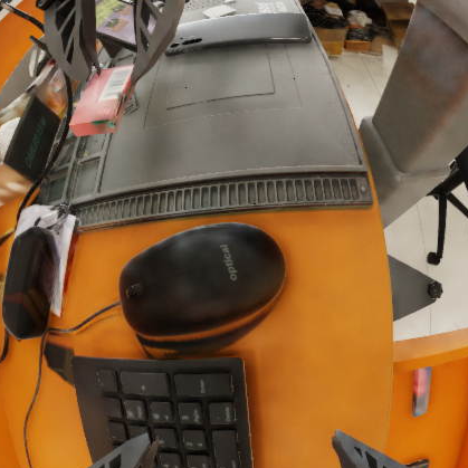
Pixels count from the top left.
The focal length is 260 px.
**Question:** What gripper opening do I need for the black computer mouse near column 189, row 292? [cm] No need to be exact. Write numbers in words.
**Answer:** six centimetres

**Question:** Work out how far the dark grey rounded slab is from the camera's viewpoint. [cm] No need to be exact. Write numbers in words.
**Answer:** twenty centimetres

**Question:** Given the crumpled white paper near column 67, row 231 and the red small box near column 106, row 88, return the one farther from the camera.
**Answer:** the crumpled white paper

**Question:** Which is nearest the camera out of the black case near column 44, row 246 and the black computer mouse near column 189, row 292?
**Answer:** the black computer mouse

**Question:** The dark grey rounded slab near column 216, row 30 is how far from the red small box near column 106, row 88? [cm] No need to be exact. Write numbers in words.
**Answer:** twenty-one centimetres

